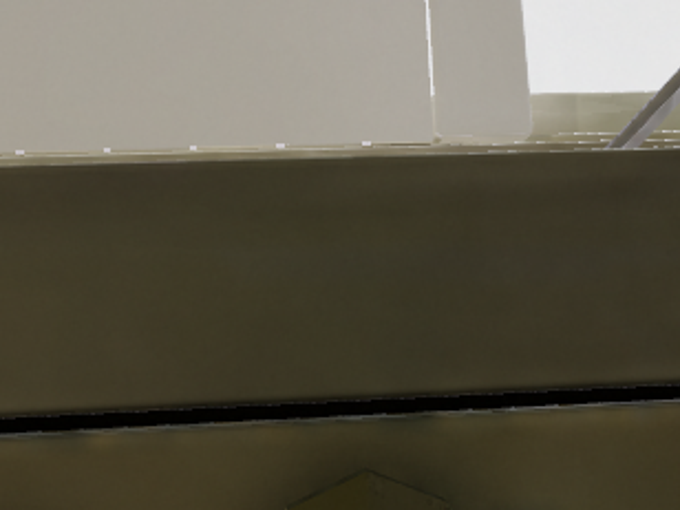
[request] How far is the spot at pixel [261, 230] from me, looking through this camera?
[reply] 157 millimetres.
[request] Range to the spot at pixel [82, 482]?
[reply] 151 millimetres.
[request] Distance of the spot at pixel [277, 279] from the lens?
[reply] 156 millimetres.
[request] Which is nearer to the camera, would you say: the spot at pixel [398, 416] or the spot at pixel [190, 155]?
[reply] The spot at pixel [398, 416].
